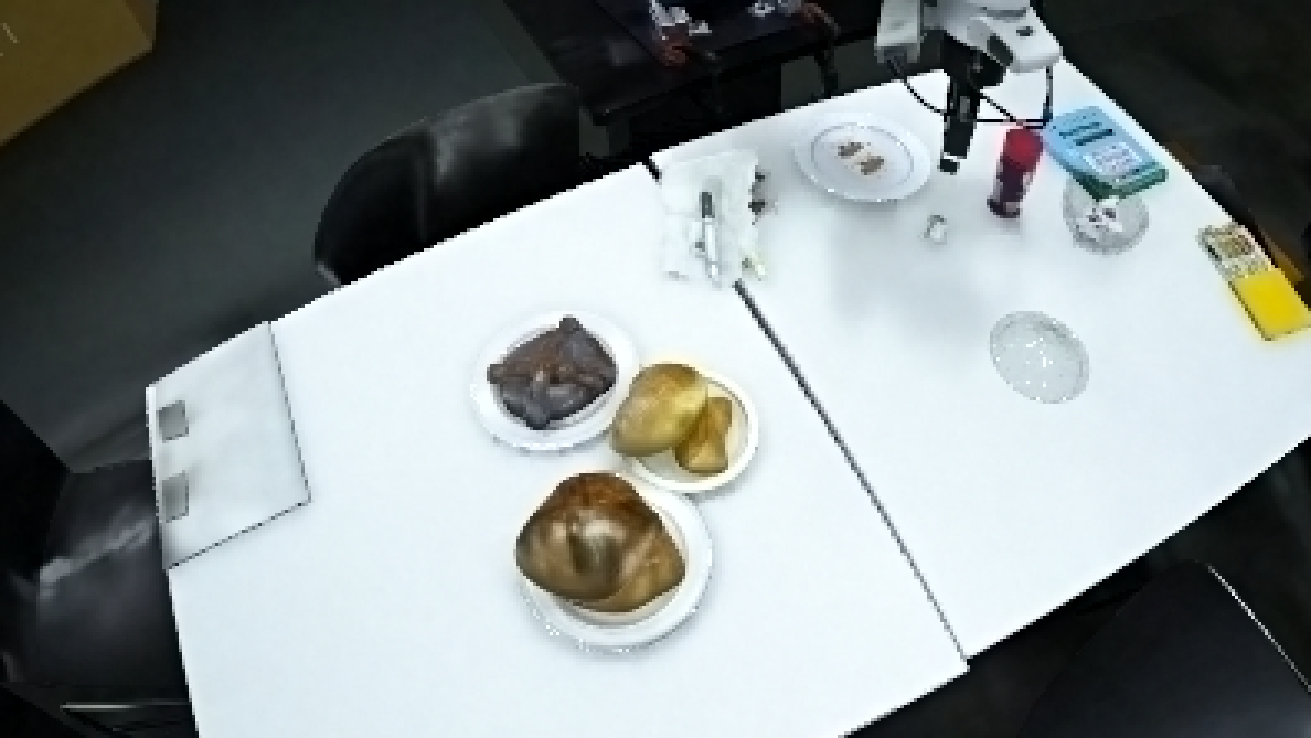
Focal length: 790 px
Query: Give your best guess for how wide the dark brown bread located at (584, 365) is.
Result: 0.126m
Query: Does the large brown bread located at (581, 511) have a width larger than 0.2m? True or false?
Result: false
